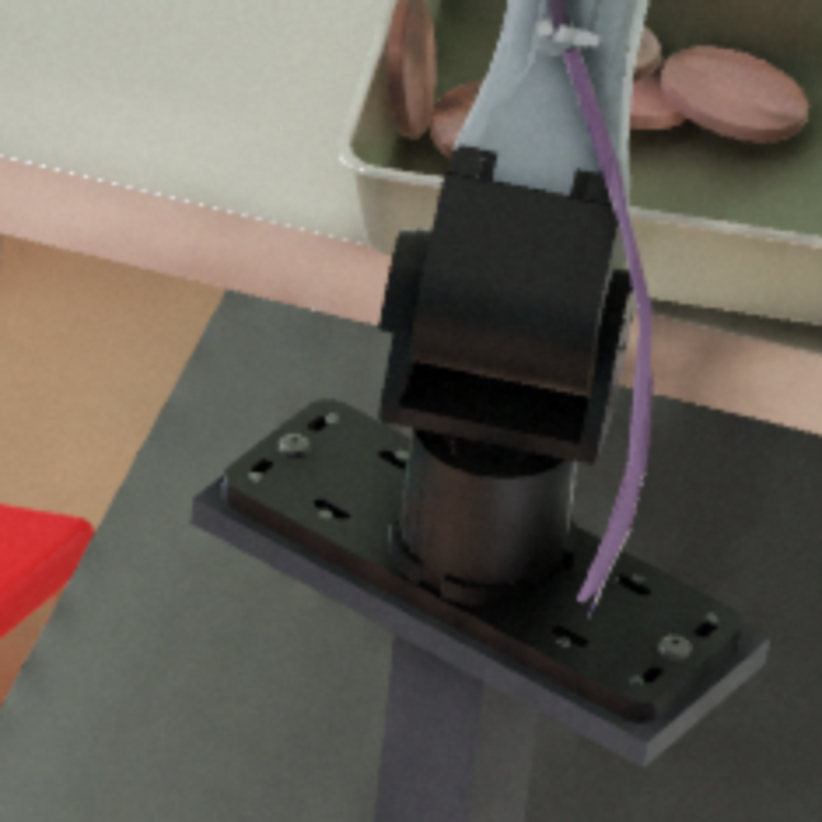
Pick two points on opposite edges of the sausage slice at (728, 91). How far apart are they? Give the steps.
True size ≈ 6.1 cm
Edges: (664, 66), (803, 122)
Apparent size = √((803 - 664)² + (122 - 66)²) = 150 px
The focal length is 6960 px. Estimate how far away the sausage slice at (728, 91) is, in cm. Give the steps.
Depth = focal length · true size / apparent size = 6960 · 6.1 / 150 = 283.0 cm
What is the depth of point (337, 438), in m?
2.64
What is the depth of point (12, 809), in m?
3.23
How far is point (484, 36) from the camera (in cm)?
288.4
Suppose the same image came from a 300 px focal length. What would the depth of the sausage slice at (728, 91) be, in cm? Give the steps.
Depth = focal length · true size / apparent size = 300 · 6.1 / 150 = 12.2 cm
